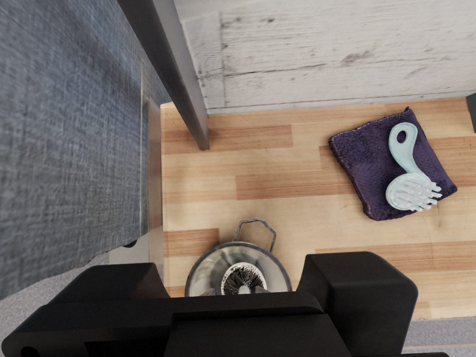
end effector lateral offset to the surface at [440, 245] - Right: 23.6 cm
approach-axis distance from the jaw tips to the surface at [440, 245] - 4.8 cm
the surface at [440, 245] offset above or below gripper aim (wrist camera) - Up: 0.6 cm
